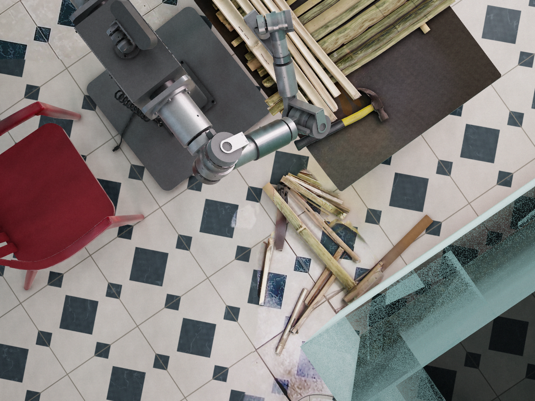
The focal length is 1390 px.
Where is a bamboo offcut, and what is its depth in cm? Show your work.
Location: (393, 255)
Edge pixels: (345, 301), (430, 218)
Span in the image = √((430 - 345)² + (301 - 218)²) = 119 px
Actual span ≈ 41.5 cm
Distance = focal length × actual span / span in the image = 1390 × 41.5 / 119 = 484.7 cm
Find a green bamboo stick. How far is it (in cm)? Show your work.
Location: (335, 270)
Edge pixels: (264, 185), (352, 287)
Span in the image = √((352 - 264)² + (287 - 185)²) = 135 px
Actual span ≈ 47.2 cm
Distance = focal length × actual span / span in the image = 1390 × 47.2 / 135 = 486.0 cm
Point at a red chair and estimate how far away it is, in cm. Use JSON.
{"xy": [60, 211], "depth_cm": 468.4}
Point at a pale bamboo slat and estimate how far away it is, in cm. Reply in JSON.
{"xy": [322, 92], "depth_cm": 438.3}
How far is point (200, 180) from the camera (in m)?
3.964
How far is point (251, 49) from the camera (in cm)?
440.2
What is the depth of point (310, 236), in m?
4.874
